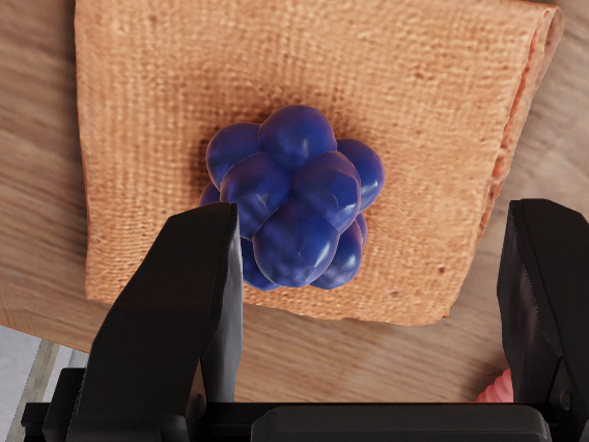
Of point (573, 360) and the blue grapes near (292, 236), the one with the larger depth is the blue grapes near (292, 236).
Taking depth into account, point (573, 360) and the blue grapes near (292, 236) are 0.08 meters apart.
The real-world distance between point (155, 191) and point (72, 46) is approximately 0.04 meters.
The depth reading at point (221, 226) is 0.14 meters.
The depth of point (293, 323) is 0.27 meters.
